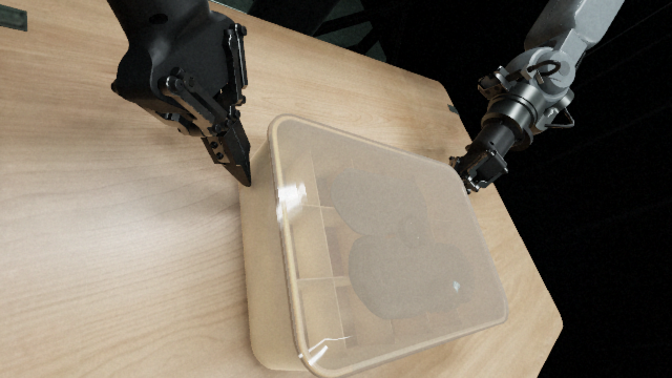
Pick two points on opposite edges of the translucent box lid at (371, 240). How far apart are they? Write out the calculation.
Real size ≈ 19.8 cm
Edge pixels: (332, 127), (411, 354)
Size in pixels = √((411 − 332)² + (354 − 127)²) = 240 px
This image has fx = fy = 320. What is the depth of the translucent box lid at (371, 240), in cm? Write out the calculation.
Depth = focal length × real size ÷ size in pixels = 320 × 19.8 ÷ 240 = 26.4 cm
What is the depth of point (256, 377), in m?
0.24
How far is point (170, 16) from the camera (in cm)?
16.6
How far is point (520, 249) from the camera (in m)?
0.68
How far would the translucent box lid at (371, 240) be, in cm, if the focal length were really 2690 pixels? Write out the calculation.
Depth = focal length × real size ÷ size in pixels = 2690 × 19.8 ÷ 240 = 221.9 cm
